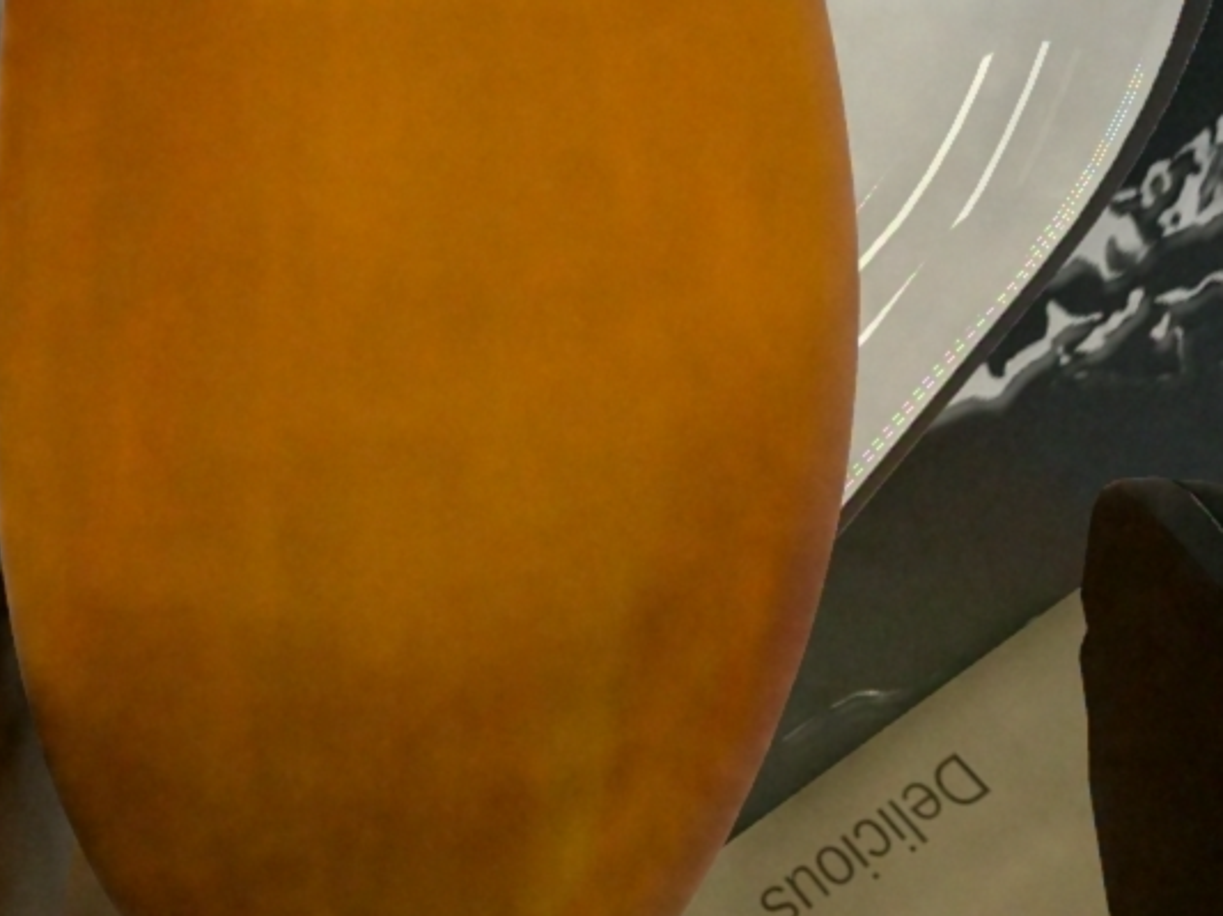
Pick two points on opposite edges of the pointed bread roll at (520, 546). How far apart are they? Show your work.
Actual size ≈ 5.1 cm
Edges: (0, 546), (832, 546)
Size in the image = 832 - 0 = 832 px
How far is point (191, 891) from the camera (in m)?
0.098
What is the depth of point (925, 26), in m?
0.154
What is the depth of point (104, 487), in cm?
8.0
